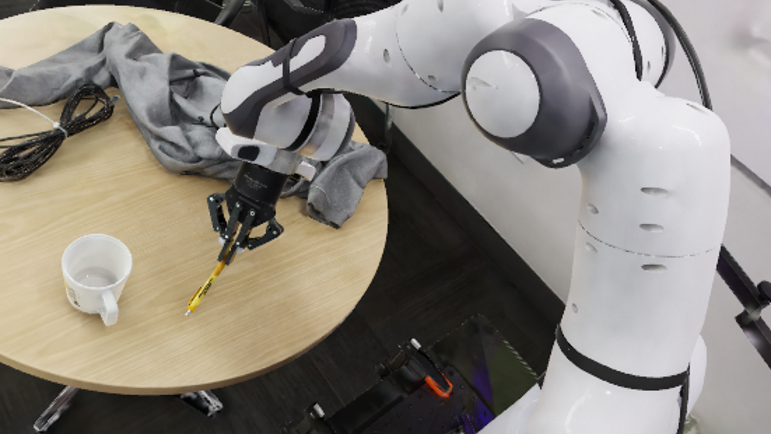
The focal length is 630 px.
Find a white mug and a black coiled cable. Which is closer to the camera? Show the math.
White mug: at (91, 256), depth ≈ 95.3 cm
Black coiled cable: at (31, 157), depth ≈ 106.9 cm
Depths: 95.3 < 106.9
Answer: white mug
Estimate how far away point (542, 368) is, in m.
2.124
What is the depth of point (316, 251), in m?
1.158
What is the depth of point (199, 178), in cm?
118.1
